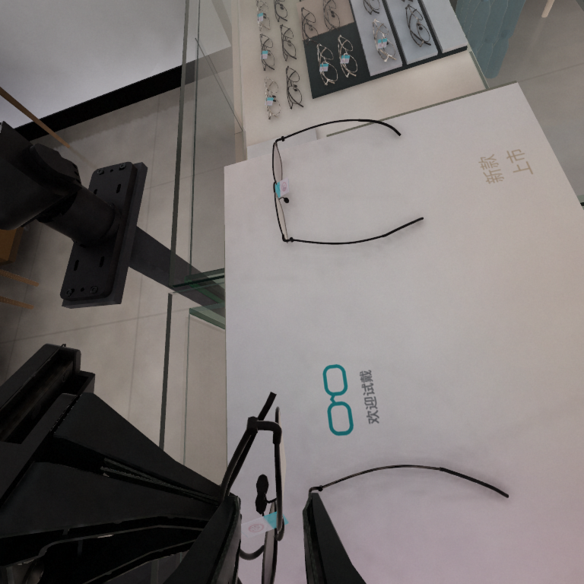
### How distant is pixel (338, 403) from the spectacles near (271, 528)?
13.6 cm

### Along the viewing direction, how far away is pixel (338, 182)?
33.3 cm

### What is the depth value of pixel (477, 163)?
29.7 cm

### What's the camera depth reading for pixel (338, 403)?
26.0 cm

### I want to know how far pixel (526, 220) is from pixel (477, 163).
7.4 cm

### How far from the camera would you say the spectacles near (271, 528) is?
13.4 cm

